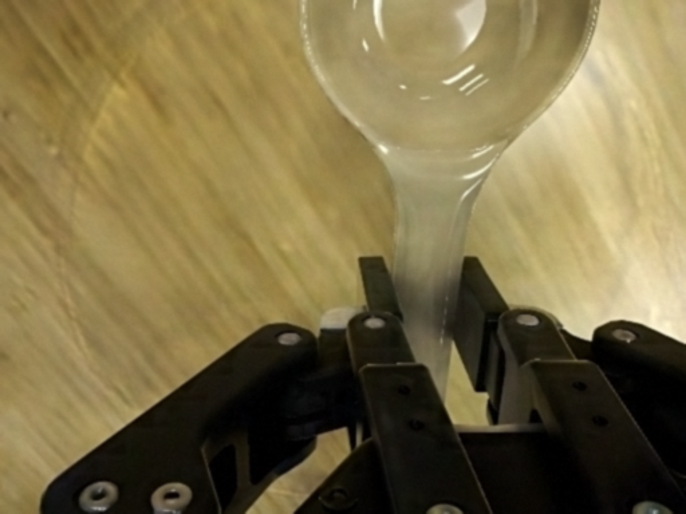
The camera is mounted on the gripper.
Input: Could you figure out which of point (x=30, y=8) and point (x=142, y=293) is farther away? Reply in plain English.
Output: Point (x=142, y=293), it's more distant.
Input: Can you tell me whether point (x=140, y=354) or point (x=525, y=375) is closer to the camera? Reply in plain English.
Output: Point (x=525, y=375) is closer to the camera.
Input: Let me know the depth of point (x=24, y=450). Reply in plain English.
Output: Close to 290 mm.
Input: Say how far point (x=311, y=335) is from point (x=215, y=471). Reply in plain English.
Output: Roughly 31 mm.
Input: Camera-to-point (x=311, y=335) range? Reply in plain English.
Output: About 121 mm from the camera.
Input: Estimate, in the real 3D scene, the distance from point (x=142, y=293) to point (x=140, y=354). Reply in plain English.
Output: Roughly 30 mm in a straight line.
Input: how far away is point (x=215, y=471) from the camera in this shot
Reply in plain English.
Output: Looks like 108 mm.
